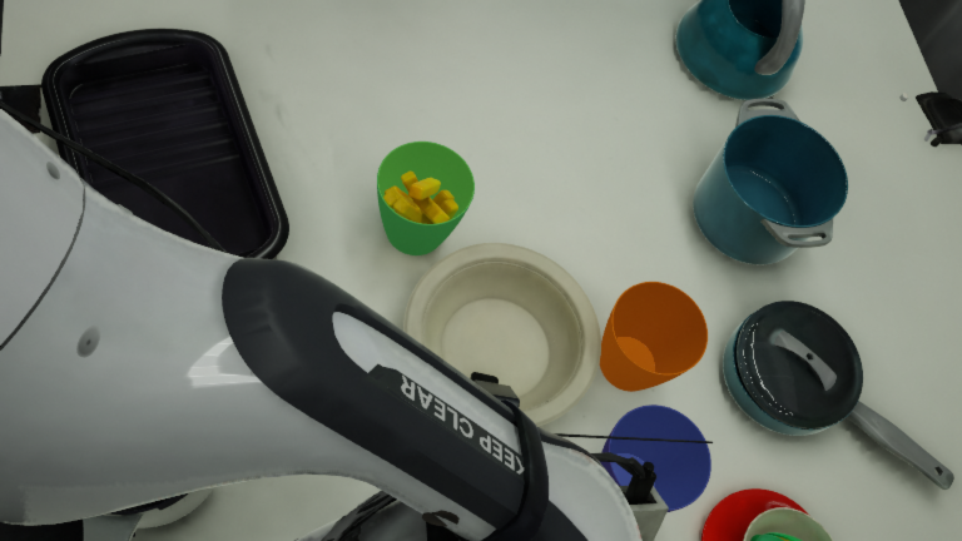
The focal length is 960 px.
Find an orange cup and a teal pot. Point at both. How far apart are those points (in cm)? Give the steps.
Orange cup: pixel (662, 340), depth ≈ 79.8 cm
Teal pot: pixel (739, 199), depth ≈ 80.3 cm
Difference in the image plane ≈ 13.5 cm
Depth difference = 80.3 - 79.8 = 0.5 cm
Straight-line distance = √(difference in the image plane² + depth difference²) = √(13.5² + 0.5²) = 13.5 cm
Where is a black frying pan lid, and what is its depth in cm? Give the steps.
Location: (813, 348)
Edges: (750, 315), (849, 414)
Apparent size = √((849 - 750)² + (414 - 315)²) = 140 px
Actual size ≈ 11.2 cm
Distance from the camera = focal length × actual size / apparent size = 960 × 11.2 / 140 = 76.8 cm
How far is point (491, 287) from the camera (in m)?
0.806
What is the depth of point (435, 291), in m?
0.766
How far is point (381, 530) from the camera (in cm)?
43.8
